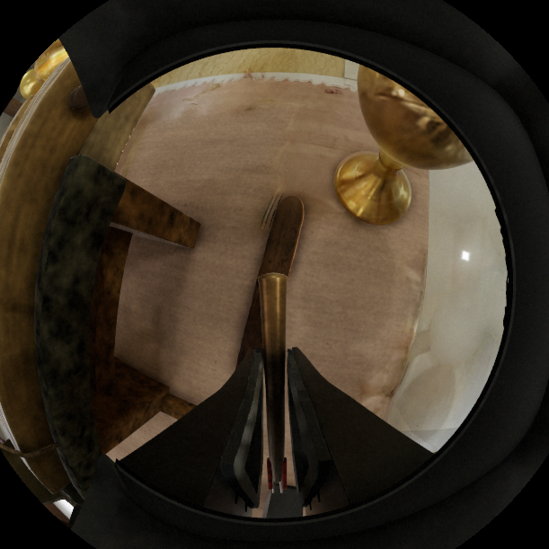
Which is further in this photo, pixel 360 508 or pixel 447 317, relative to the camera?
pixel 447 317

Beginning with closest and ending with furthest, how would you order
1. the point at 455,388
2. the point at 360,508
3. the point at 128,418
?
the point at 360,508, the point at 128,418, the point at 455,388

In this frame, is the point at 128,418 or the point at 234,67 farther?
the point at 234,67

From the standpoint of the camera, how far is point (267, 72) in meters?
0.319

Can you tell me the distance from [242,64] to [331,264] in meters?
0.469

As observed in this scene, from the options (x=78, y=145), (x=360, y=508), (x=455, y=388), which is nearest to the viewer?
(x=360, y=508)

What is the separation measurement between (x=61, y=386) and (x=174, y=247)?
255mm

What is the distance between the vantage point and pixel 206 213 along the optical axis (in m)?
0.310

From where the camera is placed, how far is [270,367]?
0.293 ft

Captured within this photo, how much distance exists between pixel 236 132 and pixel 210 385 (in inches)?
15.69

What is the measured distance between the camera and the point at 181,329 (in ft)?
1.003

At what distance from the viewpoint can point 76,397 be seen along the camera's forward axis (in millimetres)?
100

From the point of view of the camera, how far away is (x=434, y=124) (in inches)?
3.23

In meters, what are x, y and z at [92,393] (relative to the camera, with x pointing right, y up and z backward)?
(-0.246, -0.159, -0.201)

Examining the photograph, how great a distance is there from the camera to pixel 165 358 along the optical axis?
307 mm

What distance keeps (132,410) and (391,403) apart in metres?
0.362

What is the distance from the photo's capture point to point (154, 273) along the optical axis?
317mm

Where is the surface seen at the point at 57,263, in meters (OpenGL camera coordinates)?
(-0.122, 0.007, -0.083)

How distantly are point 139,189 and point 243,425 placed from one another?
208mm

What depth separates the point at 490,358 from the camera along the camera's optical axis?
9.36 inches

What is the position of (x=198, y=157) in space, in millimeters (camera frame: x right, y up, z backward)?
(-125, 192, -319)

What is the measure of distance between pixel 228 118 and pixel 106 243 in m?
0.283

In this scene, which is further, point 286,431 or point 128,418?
point 286,431
